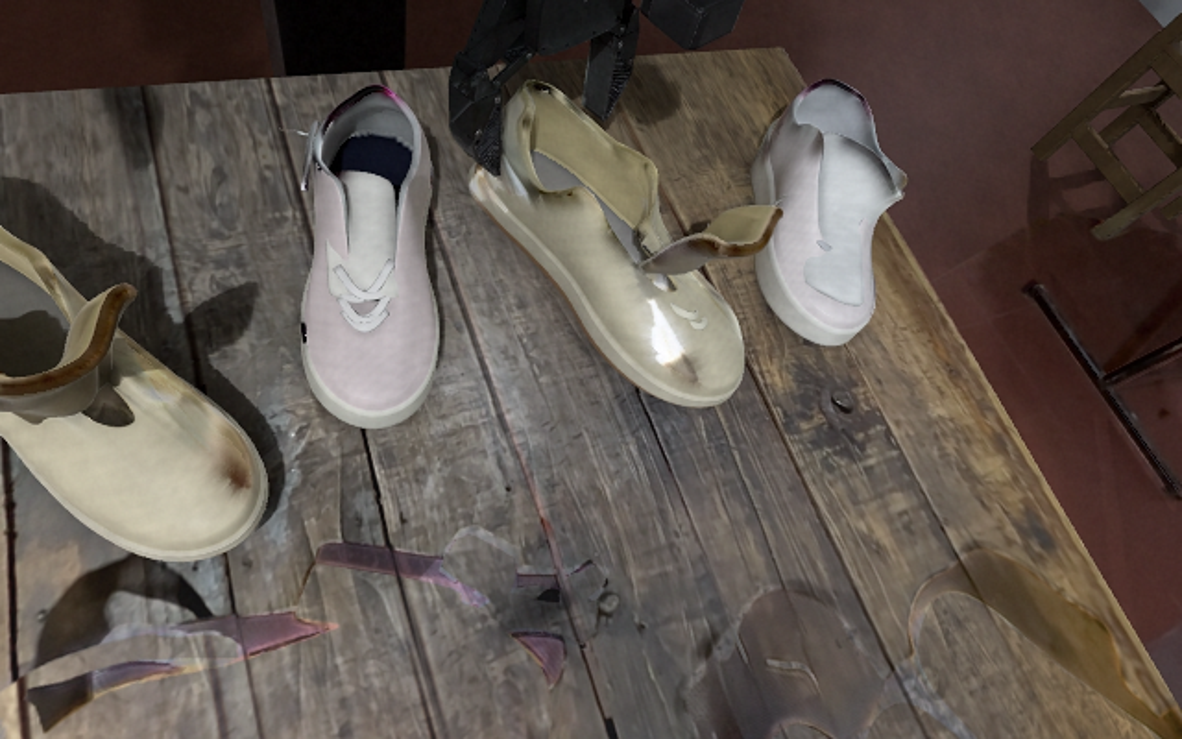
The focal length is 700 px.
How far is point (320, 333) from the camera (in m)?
0.466
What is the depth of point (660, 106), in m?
0.708
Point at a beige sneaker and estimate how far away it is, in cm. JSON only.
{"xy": [558, 156], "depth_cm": 60.0}
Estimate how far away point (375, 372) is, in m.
0.461
